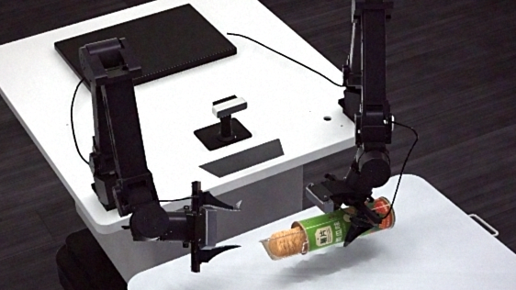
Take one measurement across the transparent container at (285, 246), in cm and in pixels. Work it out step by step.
Physical size ≈ 5.2 cm
Edges: (280, 232), (288, 257)
Size in the image = √((288 - 280)² + (257 - 232)²) = 26 px
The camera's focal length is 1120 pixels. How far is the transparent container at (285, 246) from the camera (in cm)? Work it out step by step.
Depth = focal length · physical size / size in the image = 1120 · 5.2 / 26 = 224.0 cm
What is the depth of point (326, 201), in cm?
212.5
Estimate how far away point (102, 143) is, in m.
2.17
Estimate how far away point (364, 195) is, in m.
2.16
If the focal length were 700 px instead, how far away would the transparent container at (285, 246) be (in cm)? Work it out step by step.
Depth = focal length · physical size / size in the image = 700 · 5.2 / 26 = 140.0 cm
